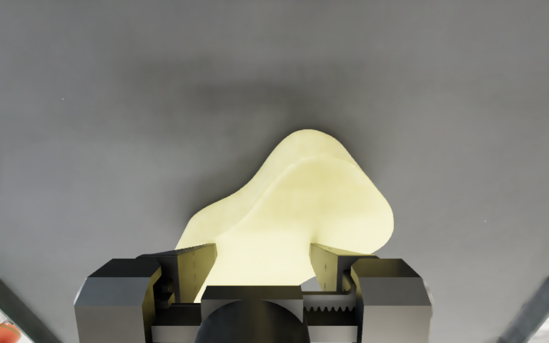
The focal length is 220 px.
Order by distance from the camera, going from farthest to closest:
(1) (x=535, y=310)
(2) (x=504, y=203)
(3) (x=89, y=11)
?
(1) (x=535, y=310), (2) (x=504, y=203), (3) (x=89, y=11)

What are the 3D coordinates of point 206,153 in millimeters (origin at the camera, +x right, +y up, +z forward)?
(-71, 18, 229)

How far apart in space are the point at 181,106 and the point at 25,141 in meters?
0.171

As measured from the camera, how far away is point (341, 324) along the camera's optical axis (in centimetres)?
11.6

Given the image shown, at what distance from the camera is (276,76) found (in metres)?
0.195

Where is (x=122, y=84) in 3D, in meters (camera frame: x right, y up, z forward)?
(-0.138, 0.079, 0.199)

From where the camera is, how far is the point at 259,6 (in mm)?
172

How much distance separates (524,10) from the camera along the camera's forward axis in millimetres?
172

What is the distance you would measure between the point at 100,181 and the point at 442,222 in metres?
0.406

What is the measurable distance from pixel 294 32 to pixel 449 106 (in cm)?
16.0

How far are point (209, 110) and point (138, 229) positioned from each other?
0.604 ft

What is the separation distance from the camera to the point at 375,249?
7.95 inches

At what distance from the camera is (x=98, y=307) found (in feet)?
0.352

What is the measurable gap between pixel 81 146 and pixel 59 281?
0.243 m

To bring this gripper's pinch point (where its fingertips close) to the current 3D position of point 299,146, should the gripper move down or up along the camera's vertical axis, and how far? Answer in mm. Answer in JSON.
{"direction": "up", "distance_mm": 92}

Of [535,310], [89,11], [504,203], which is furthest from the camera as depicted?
[535,310]

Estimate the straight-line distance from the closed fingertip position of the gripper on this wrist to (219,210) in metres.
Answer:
0.063

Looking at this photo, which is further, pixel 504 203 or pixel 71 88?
pixel 504 203

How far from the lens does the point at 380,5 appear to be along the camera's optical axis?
0.562 feet

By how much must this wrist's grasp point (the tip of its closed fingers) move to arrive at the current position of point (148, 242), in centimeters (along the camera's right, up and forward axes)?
(-15.5, -2.2, 7.7)

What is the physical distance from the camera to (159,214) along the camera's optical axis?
0.266 m

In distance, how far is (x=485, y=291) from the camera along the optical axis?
0.331 meters

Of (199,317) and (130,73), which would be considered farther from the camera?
(130,73)

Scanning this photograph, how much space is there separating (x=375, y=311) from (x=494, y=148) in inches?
9.12

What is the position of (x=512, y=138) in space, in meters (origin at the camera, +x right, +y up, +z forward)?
(0.240, 0.033, 0.220)

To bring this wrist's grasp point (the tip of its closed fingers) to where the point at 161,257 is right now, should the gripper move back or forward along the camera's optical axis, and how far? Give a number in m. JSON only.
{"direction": "back", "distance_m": 0.073}

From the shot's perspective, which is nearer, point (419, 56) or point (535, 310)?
point (419, 56)
